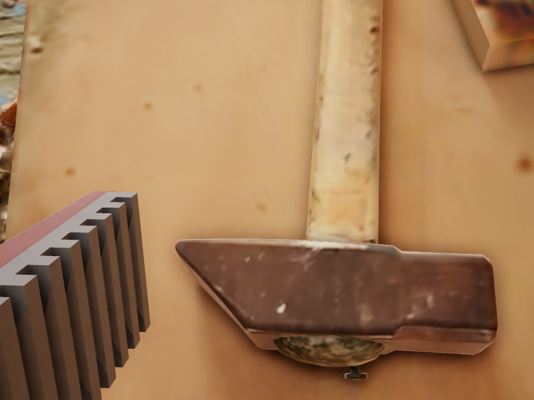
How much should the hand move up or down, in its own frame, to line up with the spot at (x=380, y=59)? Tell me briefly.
You'd move 2.2 cm up.
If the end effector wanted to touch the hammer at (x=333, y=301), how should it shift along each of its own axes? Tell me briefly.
About 0.2 cm left, 2.2 cm down and 2.8 cm forward.
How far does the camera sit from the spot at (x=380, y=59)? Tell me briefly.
Looks like 13.9 cm.
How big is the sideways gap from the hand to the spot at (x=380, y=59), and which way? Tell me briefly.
Looks like 0.9 cm right.
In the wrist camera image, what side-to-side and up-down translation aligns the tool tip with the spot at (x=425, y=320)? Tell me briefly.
1.6 cm right and 2.4 cm down should do it.
